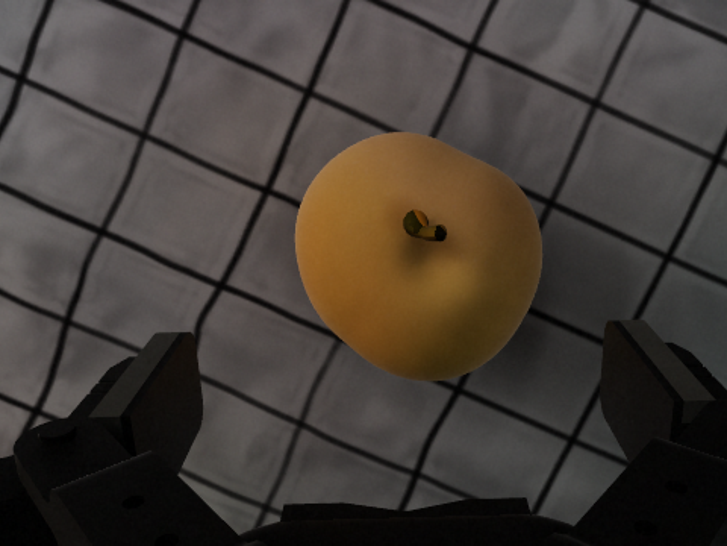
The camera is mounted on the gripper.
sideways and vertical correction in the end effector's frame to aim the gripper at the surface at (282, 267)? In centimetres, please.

4.2 cm to the left, then 1.5 cm down

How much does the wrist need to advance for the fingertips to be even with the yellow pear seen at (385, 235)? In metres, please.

0.039 m

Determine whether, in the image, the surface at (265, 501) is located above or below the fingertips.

Below

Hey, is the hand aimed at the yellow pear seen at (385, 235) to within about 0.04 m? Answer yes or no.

Yes

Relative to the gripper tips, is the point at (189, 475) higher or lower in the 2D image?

Lower

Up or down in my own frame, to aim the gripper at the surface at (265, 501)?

Down

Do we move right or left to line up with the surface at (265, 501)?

Left

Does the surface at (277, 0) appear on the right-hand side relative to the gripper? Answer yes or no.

No

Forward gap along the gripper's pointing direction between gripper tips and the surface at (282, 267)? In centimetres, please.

10.8 cm

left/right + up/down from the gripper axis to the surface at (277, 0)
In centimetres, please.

4.2 cm to the left, then 7.9 cm up

